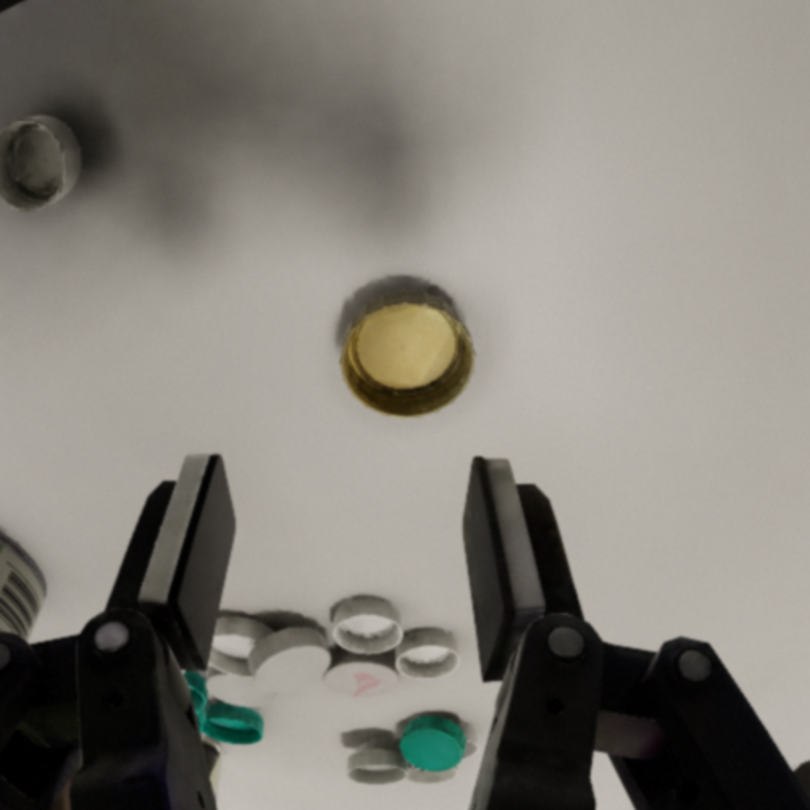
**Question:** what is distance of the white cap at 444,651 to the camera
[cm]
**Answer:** 28.2 cm

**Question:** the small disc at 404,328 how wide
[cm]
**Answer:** 4.0 cm

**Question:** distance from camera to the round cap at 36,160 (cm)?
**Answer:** 14.5 cm

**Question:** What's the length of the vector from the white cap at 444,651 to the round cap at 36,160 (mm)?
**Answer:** 277 mm

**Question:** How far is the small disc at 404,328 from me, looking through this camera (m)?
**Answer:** 0.179 m

